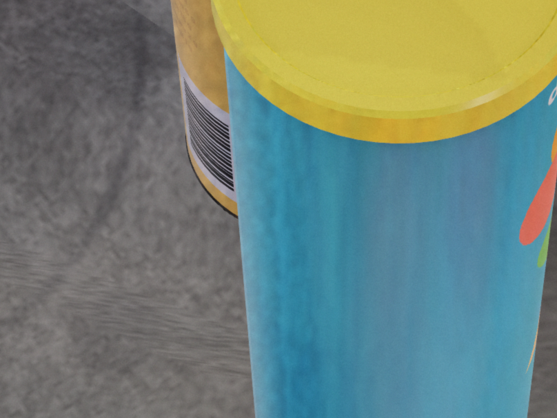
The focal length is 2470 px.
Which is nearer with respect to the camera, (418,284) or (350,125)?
(350,125)

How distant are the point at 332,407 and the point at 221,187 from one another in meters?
0.120

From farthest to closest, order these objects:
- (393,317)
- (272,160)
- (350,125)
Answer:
(393,317), (272,160), (350,125)

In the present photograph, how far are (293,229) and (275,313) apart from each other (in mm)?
44

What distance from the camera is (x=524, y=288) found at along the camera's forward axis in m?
0.524

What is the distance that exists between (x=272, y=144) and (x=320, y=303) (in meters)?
0.052

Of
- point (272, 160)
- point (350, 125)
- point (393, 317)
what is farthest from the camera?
point (393, 317)

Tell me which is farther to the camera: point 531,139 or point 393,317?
point 393,317

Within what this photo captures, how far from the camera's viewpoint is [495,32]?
1.474ft

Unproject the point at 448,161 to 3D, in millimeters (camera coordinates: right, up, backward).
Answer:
(31, 9, -458)

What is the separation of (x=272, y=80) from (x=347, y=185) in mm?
31

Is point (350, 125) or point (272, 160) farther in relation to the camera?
point (272, 160)

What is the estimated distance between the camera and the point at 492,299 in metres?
0.513

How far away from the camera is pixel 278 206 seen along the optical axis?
1.602 ft

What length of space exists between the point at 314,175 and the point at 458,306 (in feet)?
0.184

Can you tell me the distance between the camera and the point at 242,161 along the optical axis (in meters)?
0.493

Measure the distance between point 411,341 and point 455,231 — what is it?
4.2 cm

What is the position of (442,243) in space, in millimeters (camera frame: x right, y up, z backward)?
(32, -7, -483)

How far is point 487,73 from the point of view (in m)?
0.445

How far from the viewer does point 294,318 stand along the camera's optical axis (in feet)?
1.717

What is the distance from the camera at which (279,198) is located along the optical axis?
1.591ft

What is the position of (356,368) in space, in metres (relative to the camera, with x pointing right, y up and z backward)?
(0.017, -0.034, -0.528)

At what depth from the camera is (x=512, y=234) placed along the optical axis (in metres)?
0.495
